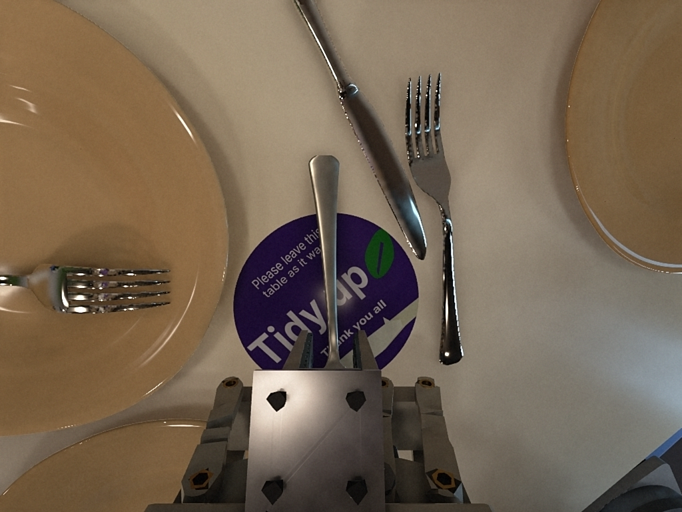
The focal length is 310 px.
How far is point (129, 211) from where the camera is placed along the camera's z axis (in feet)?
0.560

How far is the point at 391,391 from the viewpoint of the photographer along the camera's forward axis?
0.118 metres

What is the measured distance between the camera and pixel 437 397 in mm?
117

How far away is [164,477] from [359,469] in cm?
21.7

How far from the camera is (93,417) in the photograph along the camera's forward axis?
0.571ft

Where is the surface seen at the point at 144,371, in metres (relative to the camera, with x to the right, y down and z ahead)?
(-0.113, 0.066, 0.175)

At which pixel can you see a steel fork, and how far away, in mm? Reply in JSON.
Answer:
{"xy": [427, 175], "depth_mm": 194}

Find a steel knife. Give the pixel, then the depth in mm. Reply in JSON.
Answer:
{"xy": [406, 205], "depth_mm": 198}

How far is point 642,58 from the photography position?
0.201m

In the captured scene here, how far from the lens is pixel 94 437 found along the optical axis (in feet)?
0.579

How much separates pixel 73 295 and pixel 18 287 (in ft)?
0.162

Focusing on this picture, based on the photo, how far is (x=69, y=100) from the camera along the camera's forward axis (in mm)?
150

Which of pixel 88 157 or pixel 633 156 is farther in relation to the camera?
pixel 633 156

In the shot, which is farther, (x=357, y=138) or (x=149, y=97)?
(x=357, y=138)

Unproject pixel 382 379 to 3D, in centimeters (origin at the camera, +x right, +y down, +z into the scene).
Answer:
(1.7, 5.1, 12.6)

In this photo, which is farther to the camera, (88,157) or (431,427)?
(88,157)

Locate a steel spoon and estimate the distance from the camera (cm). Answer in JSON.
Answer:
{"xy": [319, 168], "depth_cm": 18.7}

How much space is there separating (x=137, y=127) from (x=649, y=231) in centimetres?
32.7

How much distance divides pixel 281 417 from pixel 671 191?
1.025 ft

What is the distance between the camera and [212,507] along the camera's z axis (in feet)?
0.229
